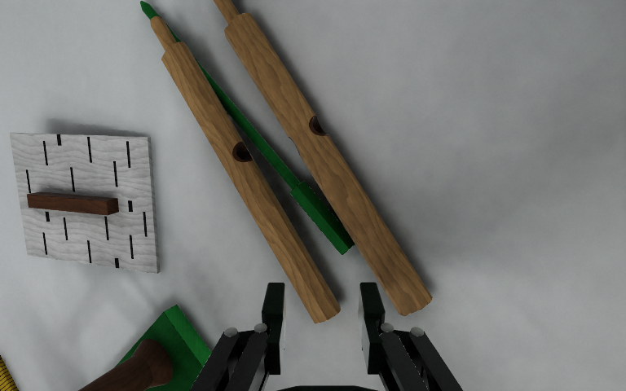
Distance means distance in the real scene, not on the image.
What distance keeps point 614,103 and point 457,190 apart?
0.063m

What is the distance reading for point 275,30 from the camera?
18.8 centimetres

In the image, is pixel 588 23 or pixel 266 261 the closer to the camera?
pixel 588 23

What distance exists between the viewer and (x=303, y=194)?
0.185m

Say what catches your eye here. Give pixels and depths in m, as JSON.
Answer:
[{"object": "green rod", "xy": [332, 228], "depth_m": 0.181}, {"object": "square panel", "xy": [105, 201], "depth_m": 0.244}, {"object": "rafter", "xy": [192, 81], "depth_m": 0.194}]

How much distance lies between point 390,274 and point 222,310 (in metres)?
0.126

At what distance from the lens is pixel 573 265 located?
5.80 inches

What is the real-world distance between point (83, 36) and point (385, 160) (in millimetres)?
232

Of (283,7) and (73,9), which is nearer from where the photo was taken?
(283,7)

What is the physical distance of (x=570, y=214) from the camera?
0.474ft

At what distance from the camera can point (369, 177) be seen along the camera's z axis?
17.9 cm

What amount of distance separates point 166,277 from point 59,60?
0.181 metres

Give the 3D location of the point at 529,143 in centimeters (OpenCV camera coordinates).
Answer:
(8.8, -2.1, 14.7)

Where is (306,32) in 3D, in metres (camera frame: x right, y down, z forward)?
(-0.003, -0.081, 0.181)

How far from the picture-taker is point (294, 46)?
0.185m

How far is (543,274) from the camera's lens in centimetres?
15.3

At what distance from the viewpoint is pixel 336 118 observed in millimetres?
182

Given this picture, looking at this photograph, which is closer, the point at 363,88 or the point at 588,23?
the point at 588,23
